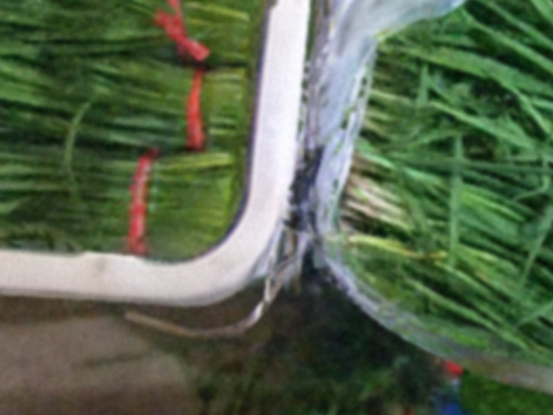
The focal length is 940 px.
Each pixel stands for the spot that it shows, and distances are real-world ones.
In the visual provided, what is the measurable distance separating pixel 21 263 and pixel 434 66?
0.341m

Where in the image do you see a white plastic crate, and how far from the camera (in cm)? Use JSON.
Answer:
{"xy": [26, 277], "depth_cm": 55.4}

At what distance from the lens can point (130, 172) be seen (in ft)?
2.389

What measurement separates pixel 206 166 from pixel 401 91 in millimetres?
162

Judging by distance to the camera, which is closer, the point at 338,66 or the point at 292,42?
the point at 292,42

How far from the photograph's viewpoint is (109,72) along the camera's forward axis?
74.2 centimetres

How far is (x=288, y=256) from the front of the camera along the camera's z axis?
636 millimetres

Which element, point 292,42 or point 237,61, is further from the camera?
point 237,61

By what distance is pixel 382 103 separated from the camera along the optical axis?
728 mm

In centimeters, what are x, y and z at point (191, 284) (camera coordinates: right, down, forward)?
(-4.8, 4.3, 53.6)

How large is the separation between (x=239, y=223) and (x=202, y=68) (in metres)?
0.238

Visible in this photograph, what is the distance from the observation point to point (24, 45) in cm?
74.3

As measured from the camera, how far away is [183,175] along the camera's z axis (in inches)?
28.74

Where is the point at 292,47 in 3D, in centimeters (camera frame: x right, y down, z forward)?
(1.0, -9.4, 55.5)

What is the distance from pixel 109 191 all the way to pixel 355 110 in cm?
19.5

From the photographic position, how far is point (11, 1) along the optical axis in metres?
0.746

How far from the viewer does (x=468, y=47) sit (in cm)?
71.3

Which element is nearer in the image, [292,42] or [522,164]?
[292,42]
